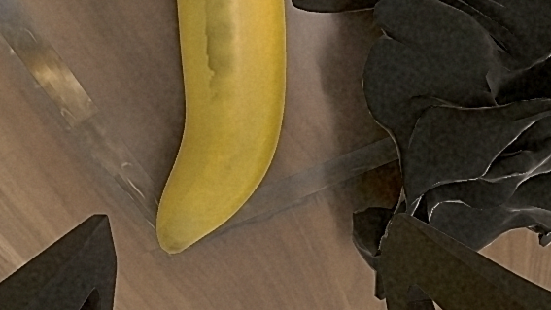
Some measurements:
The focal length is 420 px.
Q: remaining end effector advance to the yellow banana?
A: ~7.4 cm
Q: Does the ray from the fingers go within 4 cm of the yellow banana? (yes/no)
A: yes
